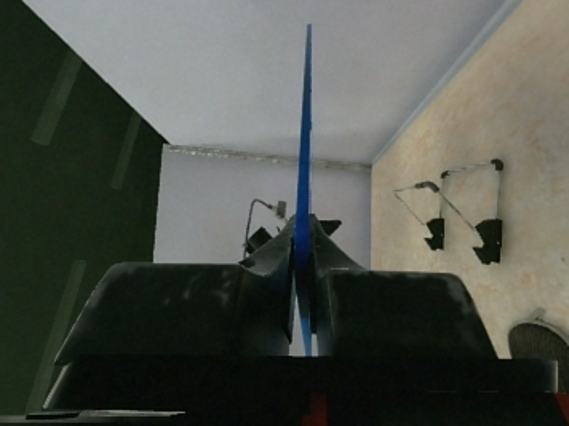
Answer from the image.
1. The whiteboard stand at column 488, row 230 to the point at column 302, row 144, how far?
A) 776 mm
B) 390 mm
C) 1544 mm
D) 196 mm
B)
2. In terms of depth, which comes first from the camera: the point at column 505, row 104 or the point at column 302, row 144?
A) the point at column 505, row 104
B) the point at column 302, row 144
B)
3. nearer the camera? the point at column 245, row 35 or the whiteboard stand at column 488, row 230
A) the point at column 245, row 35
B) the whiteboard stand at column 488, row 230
B)
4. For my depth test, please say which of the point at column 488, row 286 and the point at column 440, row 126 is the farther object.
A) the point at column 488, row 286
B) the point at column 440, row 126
B)
